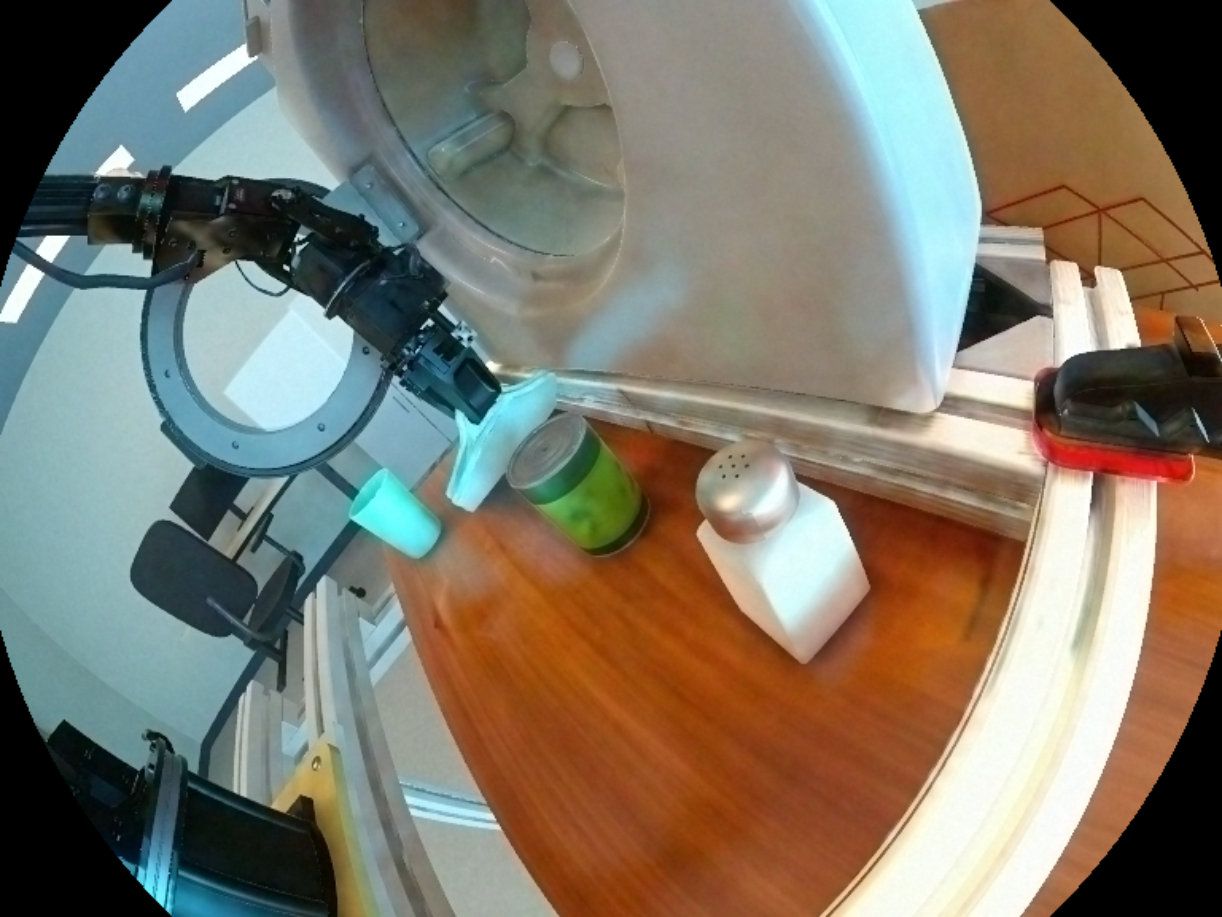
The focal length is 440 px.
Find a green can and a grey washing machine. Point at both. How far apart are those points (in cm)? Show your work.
Green can: at (556, 476), depth ~ 17.8 cm
Grey washing machine: at (770, 207), depth ~ 9.6 cm
Gap across the image ~ 9.7 cm
Depth gap = 17.8 - 9.6 = 8.2 cm
Distance = sqrt(gap across the image**2 + depth gap**2) = sqrt(9.7**2 + 8.2**2) = 12.7 cm
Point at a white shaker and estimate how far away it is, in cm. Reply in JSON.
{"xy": [782, 577], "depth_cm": 10.0}
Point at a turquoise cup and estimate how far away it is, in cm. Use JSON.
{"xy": [385, 507], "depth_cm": 29.2}
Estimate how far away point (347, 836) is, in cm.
10.4
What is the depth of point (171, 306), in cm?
20.5
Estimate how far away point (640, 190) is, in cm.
12.0
